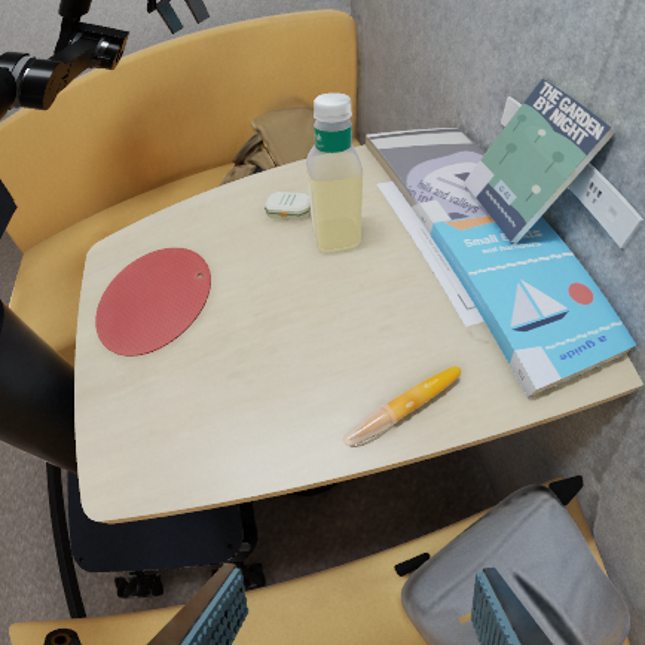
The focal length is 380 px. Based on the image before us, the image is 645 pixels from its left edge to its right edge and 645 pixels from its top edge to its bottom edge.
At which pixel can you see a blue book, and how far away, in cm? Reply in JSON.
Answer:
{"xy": [558, 324], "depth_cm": 38.2}

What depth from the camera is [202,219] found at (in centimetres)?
55.7

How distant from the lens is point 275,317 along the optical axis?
44.1 cm

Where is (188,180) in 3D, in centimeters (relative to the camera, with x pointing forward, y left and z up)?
(115.3, 45.5, 47.9)

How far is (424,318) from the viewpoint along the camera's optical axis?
0.43m

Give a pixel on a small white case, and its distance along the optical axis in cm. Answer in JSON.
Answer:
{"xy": [295, 207], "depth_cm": 51.7}

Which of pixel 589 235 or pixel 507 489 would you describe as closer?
pixel 589 235

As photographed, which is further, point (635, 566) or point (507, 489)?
point (507, 489)

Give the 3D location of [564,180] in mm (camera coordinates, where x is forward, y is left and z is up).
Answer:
(369, -281, 186)

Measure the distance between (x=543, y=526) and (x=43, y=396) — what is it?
68.3 centimetres

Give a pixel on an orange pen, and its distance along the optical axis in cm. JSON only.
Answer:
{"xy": [412, 394], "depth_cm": 35.2}

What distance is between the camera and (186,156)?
1110 mm

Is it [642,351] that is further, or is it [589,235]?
[589,235]

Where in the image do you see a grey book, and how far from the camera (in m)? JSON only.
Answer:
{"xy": [430, 186], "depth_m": 0.530}

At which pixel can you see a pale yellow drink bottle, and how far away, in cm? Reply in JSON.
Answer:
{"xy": [332, 173], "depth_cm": 38.6}

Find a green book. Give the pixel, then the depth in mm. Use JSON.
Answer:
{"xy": [546, 159], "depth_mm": 390}

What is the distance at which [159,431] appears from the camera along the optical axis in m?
0.37

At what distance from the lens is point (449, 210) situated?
49.7 cm

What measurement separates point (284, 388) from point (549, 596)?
427 mm

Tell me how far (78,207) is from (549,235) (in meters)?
1.35

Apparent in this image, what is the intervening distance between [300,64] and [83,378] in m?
1.04

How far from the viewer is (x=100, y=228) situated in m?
1.08

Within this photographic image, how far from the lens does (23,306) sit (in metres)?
0.94
